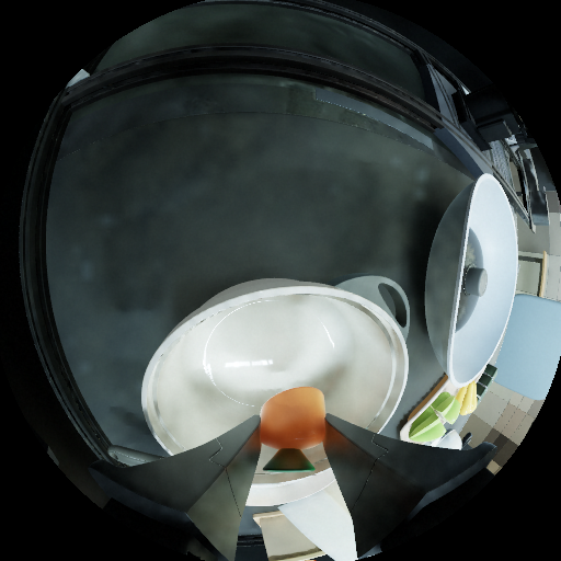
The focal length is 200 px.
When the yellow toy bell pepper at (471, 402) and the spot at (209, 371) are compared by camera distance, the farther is the yellow toy bell pepper at (471, 402).
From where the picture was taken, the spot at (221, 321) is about 10.7 centimeters away.
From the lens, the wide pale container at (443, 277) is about 9.6 centimeters away.
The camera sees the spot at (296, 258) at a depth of 11.3 centimeters.
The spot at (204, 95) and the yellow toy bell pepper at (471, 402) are 46.4 centimeters apart.
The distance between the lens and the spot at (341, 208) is 11.4 centimeters.
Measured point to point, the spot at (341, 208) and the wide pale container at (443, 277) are 7.9 centimeters apart.
